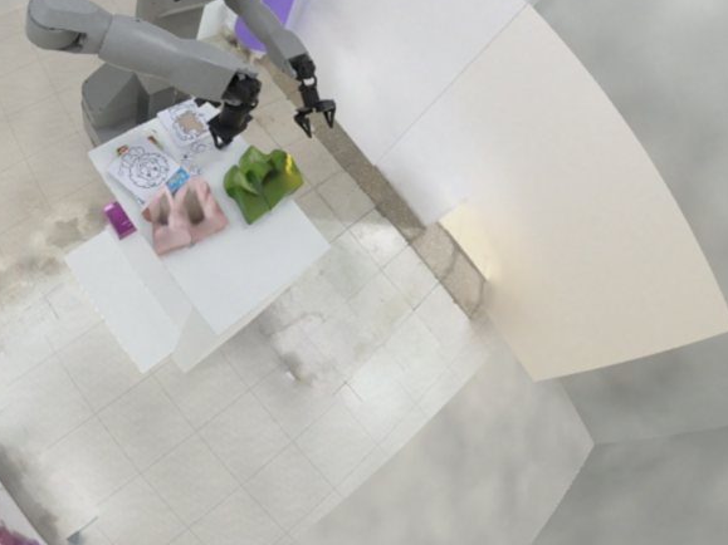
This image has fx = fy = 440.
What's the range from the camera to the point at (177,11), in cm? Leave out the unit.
109.9
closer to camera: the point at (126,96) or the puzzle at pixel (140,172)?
puzzle at pixel (140,172)
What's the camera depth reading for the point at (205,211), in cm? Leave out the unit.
96.9
